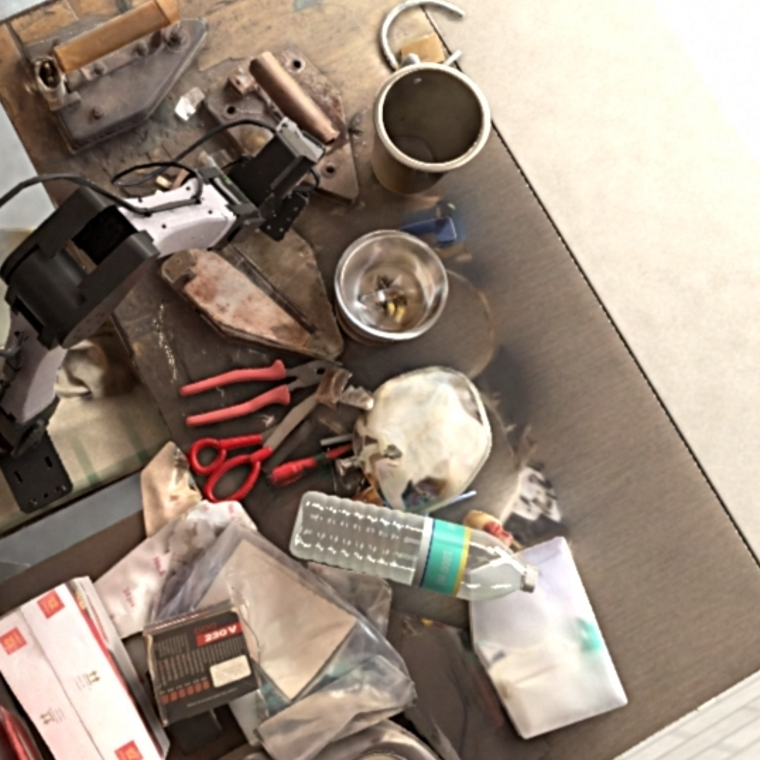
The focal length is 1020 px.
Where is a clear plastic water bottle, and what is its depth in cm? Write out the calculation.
Location: (479, 558)
Edge pixels: (296, 521), (525, 578)
Size in the image = √((525 − 296)² + (578 − 521)²) = 236 px
Physical size ≈ 26.8 cm
Distance = focal length × physical size / size in the image = 1020 × 26.8 / 236 = 115.8 cm
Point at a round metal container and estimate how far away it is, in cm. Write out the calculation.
Location: (387, 280)
Edge pixels: (335, 288), (447, 288)
Size in the image = 447 − 335 = 112 px
Physical size ≈ 13.8 cm
Distance = focal length × physical size / size in the image = 1020 × 13.8 / 112 = 125.7 cm
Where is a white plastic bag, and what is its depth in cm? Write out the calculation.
Location: (451, 435)
Edge pixels: (417, 368), (426, 512)
Size in the image = √((426 − 417)² + (512 − 368)²) = 144 px
Physical size ≈ 17.5 cm
Distance = focal length × physical size / size in the image = 1020 × 17.5 / 144 = 124.0 cm
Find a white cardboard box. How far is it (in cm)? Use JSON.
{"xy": [75, 656], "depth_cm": 109.1}
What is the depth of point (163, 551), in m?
1.226
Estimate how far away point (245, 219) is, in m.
1.102
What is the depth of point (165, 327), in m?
1.316
